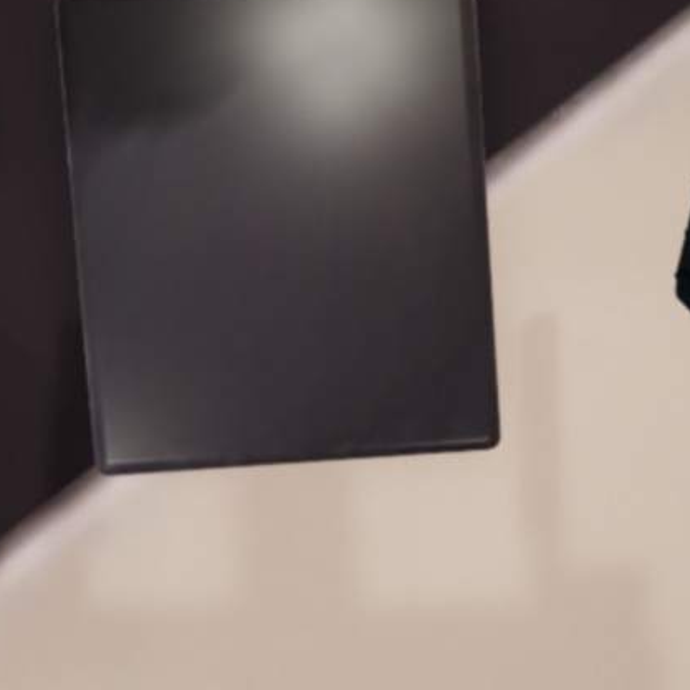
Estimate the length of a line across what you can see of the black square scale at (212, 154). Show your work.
True size: about 8.5 cm
Opposite edges: (75, 234), (486, 206)
Size in the image = sqrt((486 - 75)^2 + (234 - 206)^2) = 412 px
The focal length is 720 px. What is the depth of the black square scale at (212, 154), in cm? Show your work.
Depth = focal length * true size / size in the image = 720 * 8.5 / 412 = 14.9 cm
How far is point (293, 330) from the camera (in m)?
0.151
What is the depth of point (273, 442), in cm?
15.2
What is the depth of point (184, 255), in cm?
15.0
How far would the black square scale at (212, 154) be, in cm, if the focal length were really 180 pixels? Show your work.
Depth = focal length * true size / size in the image = 180 * 8.5 / 412 = 3.7 cm
